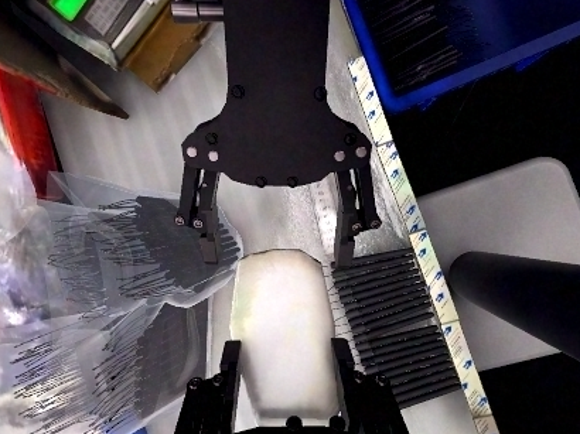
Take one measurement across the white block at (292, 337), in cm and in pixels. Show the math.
True size ≈ 5.0 cm
Endpoints: (241, 340), (335, 336)
Size in the image = sqrt((335 - 241)^2 + (340 - 336)^2) = 94 px
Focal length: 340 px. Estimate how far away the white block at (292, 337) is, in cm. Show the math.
Distance = focal length * true size / size in the image = 340 * 5.0 / 94 = 18.1 cm
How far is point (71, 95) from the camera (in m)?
0.388
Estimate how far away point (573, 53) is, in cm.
104.3
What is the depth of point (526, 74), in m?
1.068
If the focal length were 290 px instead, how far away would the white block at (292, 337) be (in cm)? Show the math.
Distance = focal length * true size / size in the image = 290 * 5.0 / 94 = 15.4 cm
